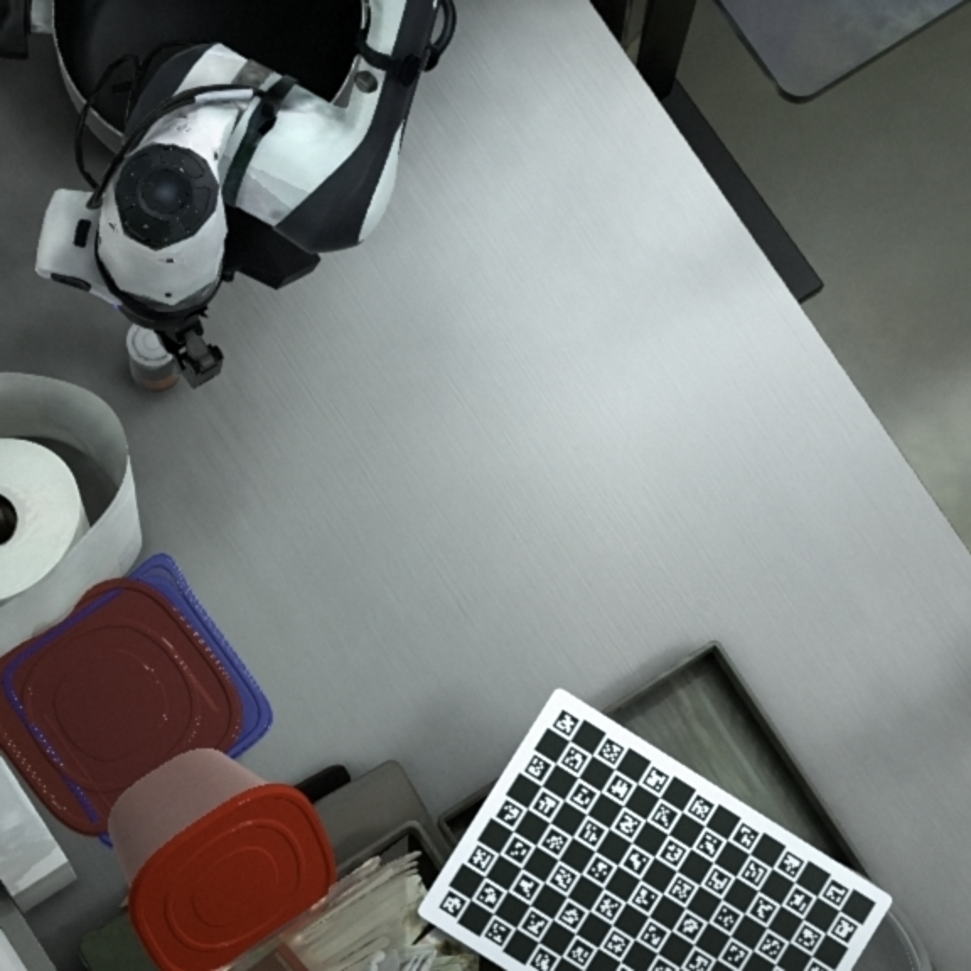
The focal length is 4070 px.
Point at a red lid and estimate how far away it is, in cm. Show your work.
Location: (134, 646)
Edges: (20, 773), (201, 637)
Apparent size = sqrt((201 - 20)**2 + (773 - 637)**2) = 226 px
Real size ~ 17.0 cm
Distance from the camera = focal length * real size / apparent size = 4070 * 17.0 / 226 = 306.2 cm
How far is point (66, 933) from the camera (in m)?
3.123
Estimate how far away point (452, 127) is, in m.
3.280
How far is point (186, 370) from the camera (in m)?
3.070
